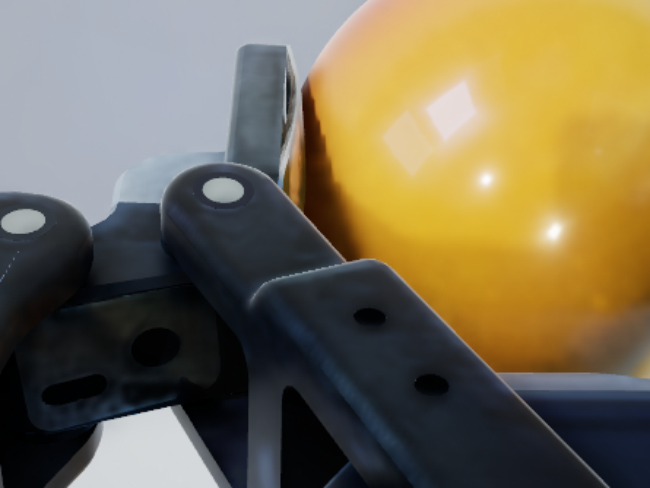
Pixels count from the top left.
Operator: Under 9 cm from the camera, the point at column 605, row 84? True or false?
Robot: False
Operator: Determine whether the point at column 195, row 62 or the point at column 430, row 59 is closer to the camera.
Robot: In the depth comparison of the point at column 195, row 62 and the point at column 430, row 59, the closer one is the point at column 430, row 59.
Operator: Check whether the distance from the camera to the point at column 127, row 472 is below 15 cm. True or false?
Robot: False
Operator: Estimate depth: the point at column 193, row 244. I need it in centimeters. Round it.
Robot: Looking through the camera, the point at column 193, row 244 is about 11 cm away.
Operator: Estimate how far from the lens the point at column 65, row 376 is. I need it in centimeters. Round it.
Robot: The camera is separated from the point at column 65, row 376 by 12 cm.
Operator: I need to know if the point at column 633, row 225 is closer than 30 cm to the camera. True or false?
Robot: True
